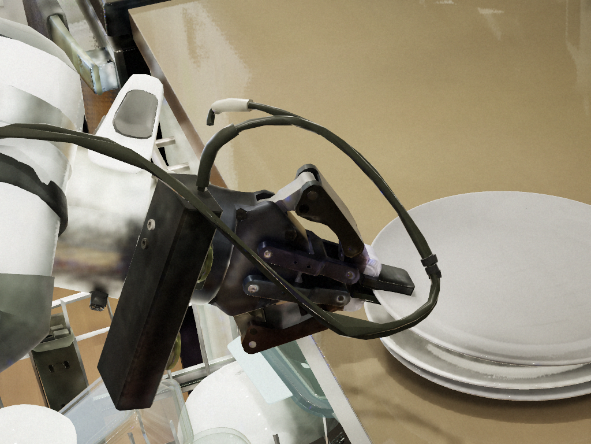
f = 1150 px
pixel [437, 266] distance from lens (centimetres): 60.5
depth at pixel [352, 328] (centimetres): 58.6
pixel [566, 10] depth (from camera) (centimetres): 124.4
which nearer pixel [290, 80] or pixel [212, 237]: pixel [212, 237]
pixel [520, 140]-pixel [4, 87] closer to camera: pixel [4, 87]
